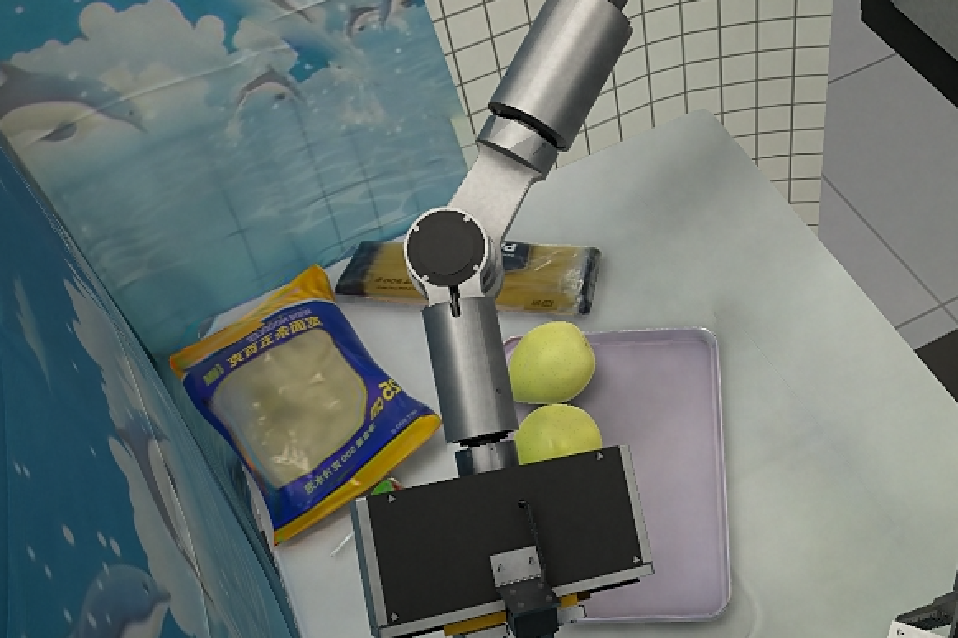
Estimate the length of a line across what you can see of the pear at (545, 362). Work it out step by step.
True size ~ 7.9 cm
Endpoints: (509, 362), (595, 362)
Size in the image = 595 - 509 = 86 px
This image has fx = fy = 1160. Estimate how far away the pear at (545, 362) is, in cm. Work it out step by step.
Depth = focal length * true size / size in the image = 1160 * 7.9 / 86 = 106.6 cm
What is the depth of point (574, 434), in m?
1.00
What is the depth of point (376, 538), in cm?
63.0
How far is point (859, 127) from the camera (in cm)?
235.0
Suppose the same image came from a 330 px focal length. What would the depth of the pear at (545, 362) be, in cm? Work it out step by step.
Depth = focal length * true size / size in the image = 330 * 7.9 / 86 = 30.3 cm
